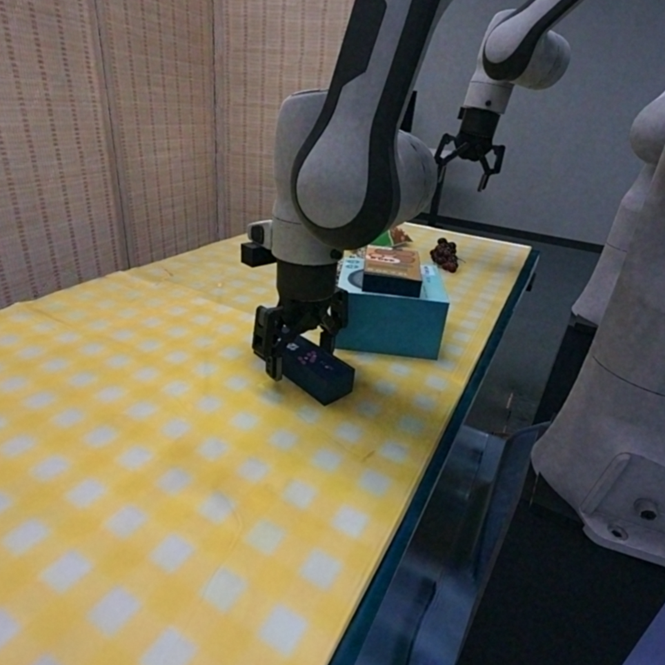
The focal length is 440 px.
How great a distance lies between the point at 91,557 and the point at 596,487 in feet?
1.44

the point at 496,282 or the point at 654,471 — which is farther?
the point at 496,282

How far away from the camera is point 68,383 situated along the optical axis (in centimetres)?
55.3

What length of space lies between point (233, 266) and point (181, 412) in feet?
1.67

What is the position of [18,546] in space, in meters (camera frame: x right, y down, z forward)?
(-0.255, 0.174, 0.359)

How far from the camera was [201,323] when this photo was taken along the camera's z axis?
72.4cm

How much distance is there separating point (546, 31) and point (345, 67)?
0.61 m

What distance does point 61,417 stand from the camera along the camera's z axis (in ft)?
1.64

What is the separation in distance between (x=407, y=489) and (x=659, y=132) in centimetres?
62.3

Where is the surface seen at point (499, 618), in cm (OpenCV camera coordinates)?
(19.6, 33.6, 53.2)

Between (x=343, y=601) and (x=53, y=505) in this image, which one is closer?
(x=343, y=601)

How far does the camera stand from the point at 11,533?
0.37 meters

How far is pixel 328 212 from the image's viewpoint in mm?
363

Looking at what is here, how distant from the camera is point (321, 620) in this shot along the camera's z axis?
1.086 ft

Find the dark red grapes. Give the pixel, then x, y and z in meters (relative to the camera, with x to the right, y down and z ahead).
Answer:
[441, 251], at (0.259, -0.194, 1.068)

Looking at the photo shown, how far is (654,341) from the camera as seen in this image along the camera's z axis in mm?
361

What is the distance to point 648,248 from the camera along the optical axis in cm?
38.4

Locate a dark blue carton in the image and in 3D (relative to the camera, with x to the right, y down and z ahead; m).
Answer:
[312,369], at (-0.025, 0.047, 0.563)
